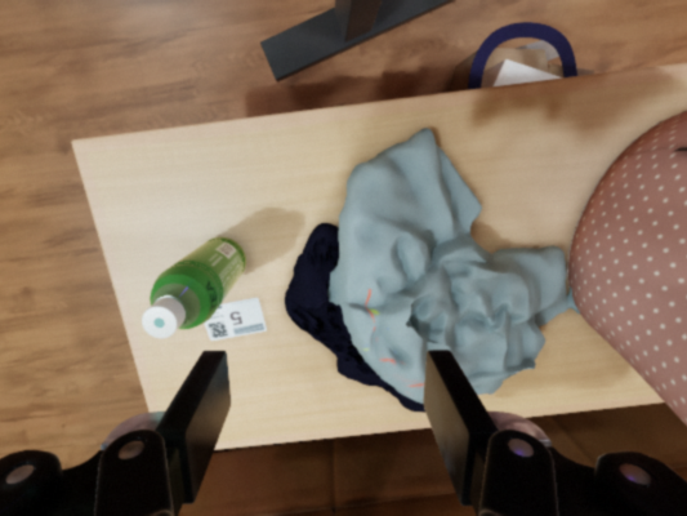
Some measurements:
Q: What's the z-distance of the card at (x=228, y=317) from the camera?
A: 52.3 centimetres
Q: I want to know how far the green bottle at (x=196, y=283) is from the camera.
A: 33.9 centimetres
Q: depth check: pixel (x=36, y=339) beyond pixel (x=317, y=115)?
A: Yes
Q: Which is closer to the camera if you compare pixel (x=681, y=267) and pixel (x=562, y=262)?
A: Pixel (x=681, y=267)
